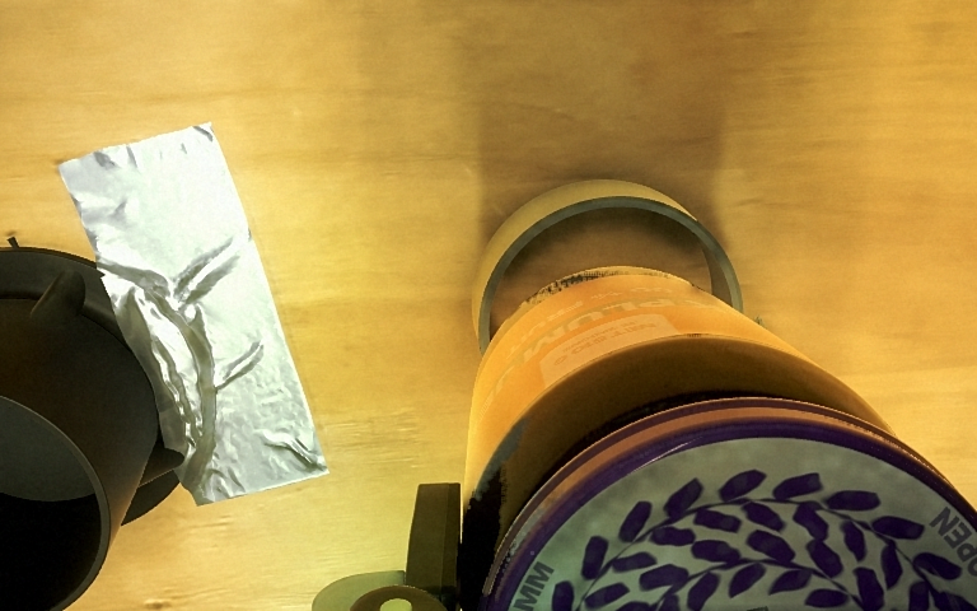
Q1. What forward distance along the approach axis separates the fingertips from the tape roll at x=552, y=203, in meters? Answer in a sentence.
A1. The gripper's remaining advance to be level with the tape roll at x=552, y=203 is 0.133 meters.

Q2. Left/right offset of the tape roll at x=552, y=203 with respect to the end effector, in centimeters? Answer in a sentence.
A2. With respect to the gripper tips, the lateral displacement of the tape roll at x=552, y=203 is 1.2 centimeters left.

